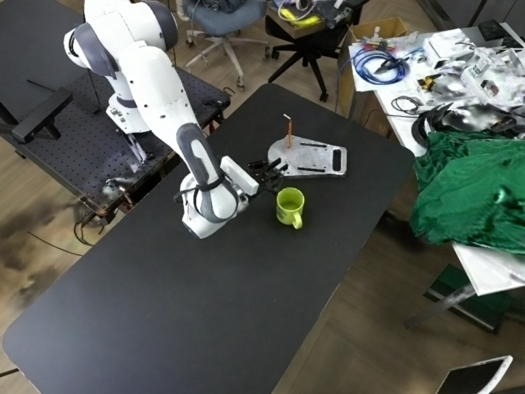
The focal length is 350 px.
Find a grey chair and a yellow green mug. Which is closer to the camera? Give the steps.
Grey chair: at (243, 16), depth ≈ 219.5 cm
Yellow green mug: at (291, 215), depth ≈ 106.8 cm
Compare the depths: 106.8 < 219.5
Answer: yellow green mug
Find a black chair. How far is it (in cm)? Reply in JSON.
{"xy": [326, 44], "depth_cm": 212.0}
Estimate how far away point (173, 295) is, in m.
1.015
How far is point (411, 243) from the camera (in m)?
1.905
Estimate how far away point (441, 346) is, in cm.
163.6
